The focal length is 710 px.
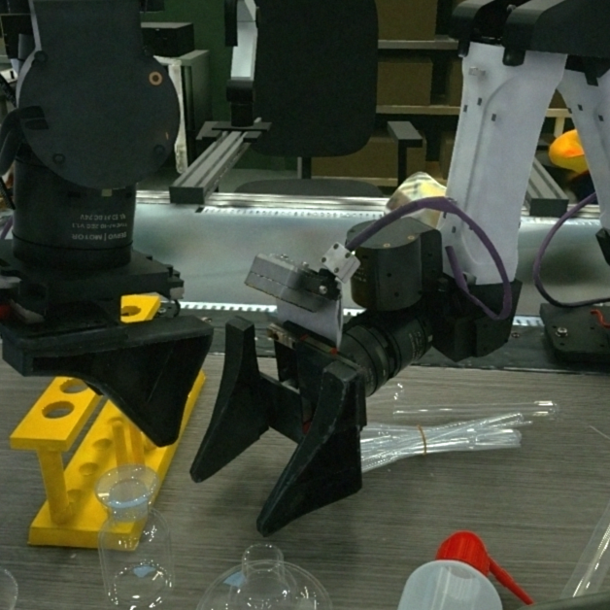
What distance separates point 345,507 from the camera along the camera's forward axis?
542 mm

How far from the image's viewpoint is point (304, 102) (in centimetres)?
231.5

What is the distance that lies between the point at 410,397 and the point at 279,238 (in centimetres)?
46.7

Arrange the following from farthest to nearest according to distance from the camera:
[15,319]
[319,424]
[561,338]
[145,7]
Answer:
[561,338] > [319,424] > [15,319] > [145,7]

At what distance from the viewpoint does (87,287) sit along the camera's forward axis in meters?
0.330

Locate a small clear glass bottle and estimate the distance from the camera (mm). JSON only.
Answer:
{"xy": [143, 559], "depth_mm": 434}

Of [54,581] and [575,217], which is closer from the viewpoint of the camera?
[54,581]

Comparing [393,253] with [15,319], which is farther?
[393,253]

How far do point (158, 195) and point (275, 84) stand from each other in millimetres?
1142

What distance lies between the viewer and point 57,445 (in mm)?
469

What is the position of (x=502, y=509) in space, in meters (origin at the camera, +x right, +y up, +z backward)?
(0.152, -0.157, -0.541)

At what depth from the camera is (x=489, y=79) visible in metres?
0.514

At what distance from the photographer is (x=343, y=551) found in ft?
1.646

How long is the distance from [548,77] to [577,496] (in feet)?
1.052

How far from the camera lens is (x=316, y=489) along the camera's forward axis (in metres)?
0.498

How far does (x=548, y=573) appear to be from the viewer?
484 millimetres

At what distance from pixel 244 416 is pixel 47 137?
1.061 ft

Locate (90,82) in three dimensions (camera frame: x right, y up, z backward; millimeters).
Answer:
(-76, 79, -251)

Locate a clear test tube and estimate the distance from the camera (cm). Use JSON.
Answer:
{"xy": [477, 411], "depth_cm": 64.1}
